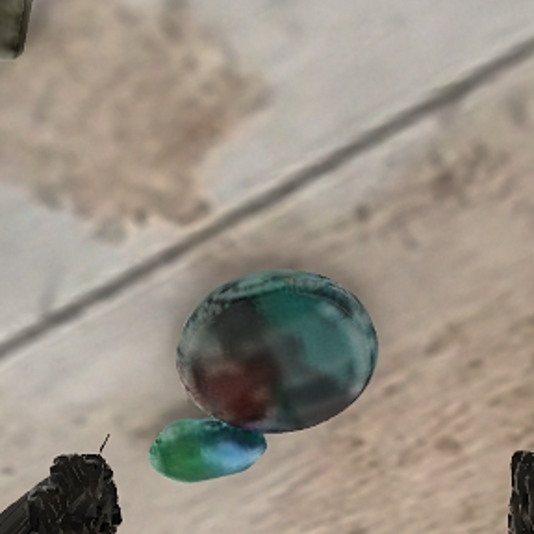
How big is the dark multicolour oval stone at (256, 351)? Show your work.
True span ≈ 3.1 cm
Opposite edges: (176, 351), (378, 351)
Span in the image = 378 - 176 = 202 px
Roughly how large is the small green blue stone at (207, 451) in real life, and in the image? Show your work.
True span ≈ 1.9 cm
Opposite edges: (148, 451), (264, 451)
Span in the image = 264 - 148 = 116 px
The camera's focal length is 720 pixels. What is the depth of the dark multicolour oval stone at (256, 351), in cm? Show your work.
Depth = focal length * true span / span in the image = 720 * 3.1 / 202 = 11.0 cm
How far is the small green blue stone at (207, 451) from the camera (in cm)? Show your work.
Depth = focal length * true span / span in the image = 720 * 1.9 / 116 = 11.8 cm
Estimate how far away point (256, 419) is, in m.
0.113
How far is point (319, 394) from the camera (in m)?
0.112
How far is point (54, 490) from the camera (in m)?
0.075
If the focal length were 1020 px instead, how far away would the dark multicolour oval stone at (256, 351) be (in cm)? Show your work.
Depth = focal length * true span / span in the image = 1020 * 3.1 / 202 = 15.7 cm
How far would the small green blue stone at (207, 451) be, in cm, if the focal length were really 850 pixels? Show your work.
Depth = focal length * true span / span in the image = 850 * 1.9 / 116 = 13.9 cm
